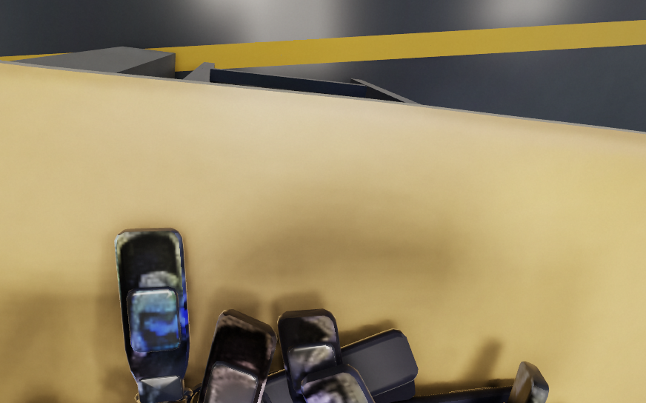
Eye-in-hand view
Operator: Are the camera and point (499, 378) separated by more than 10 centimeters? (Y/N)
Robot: Y
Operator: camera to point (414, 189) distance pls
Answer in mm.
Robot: 157 millimeters
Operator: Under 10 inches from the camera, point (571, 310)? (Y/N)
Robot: Y
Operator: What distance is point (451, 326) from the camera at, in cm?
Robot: 18.0 centimeters
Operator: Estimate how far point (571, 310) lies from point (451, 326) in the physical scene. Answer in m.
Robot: 0.046 meters
